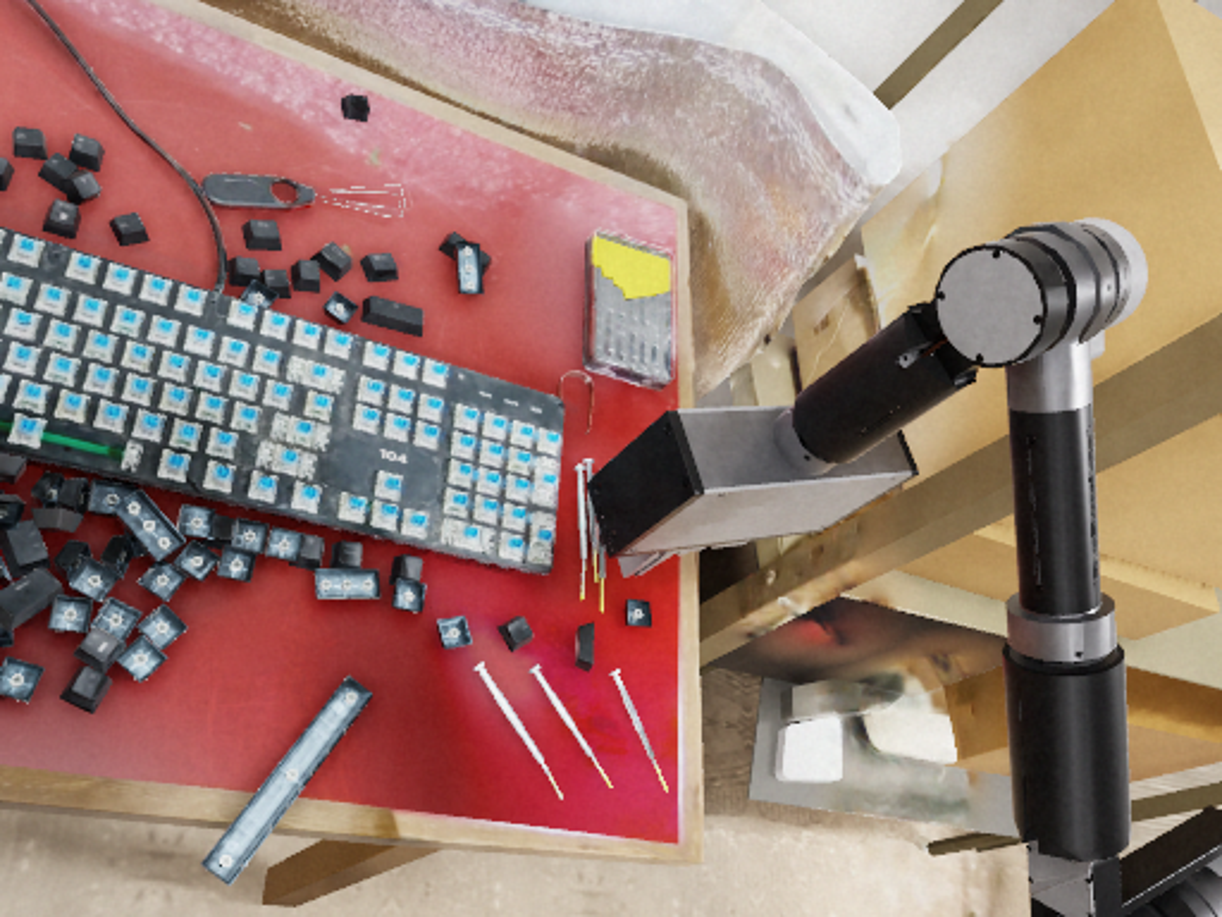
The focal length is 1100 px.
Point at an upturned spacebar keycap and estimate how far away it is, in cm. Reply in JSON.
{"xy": [239, 844], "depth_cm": 53.8}
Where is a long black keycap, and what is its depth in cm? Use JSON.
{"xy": [409, 314], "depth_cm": 72.1}
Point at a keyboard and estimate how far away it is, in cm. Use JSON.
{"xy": [237, 426], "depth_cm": 61.6}
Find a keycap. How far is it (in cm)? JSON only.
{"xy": [15, 595], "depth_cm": 52.2}
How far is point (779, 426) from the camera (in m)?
0.539
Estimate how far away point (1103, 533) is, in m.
0.883
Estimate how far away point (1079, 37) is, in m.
0.765
